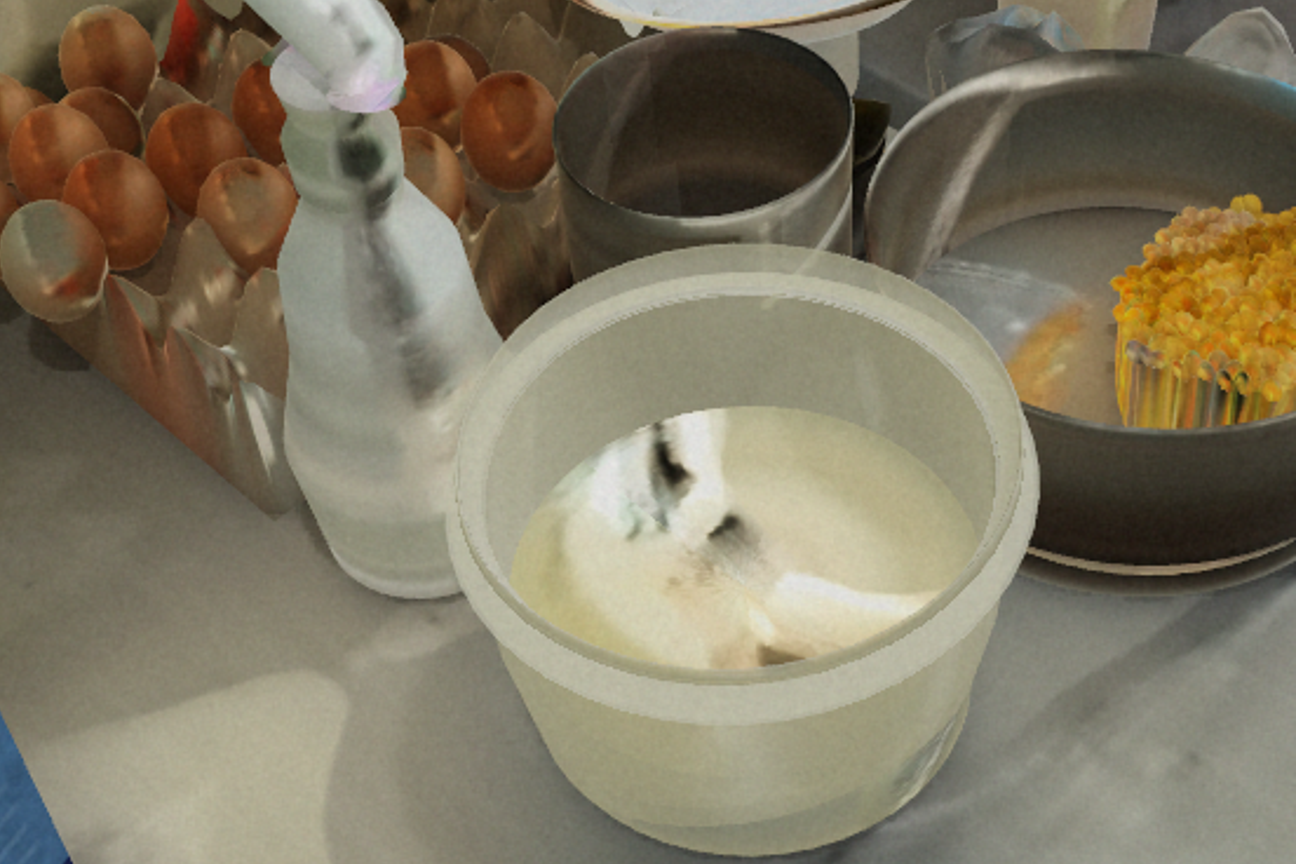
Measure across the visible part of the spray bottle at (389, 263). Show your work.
True span ≈ 6.2 cm
Opposite edges: (279, 278), (464, 253)
Span in pixels = √((464 − 279)² + (278 − 253)²) = 187 px
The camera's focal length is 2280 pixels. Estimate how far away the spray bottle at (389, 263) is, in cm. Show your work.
Distance = focal length × true span / span in pixels = 2280 × 6.2 / 187 = 75.6 cm
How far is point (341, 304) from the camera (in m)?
0.743
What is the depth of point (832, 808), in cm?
73.3
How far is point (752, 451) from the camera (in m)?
0.808
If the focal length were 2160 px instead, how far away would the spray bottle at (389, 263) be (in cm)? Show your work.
Distance = focal length × true span / span in pixels = 2160 × 6.2 / 187 = 71.6 cm
